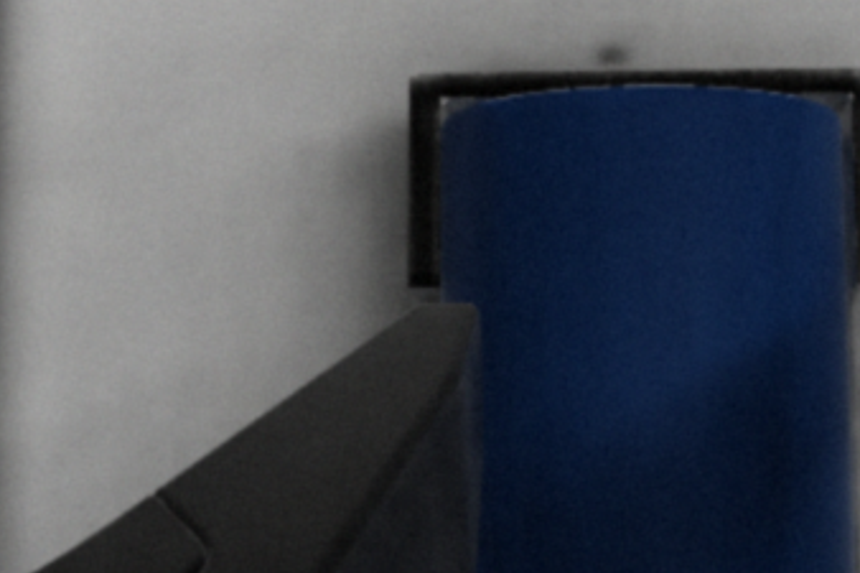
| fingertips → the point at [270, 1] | 6.8 cm |
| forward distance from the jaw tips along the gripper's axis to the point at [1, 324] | 4.0 cm |
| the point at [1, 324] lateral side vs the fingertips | left |
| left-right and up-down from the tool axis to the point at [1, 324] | left by 6.3 cm, then down by 1.7 cm |
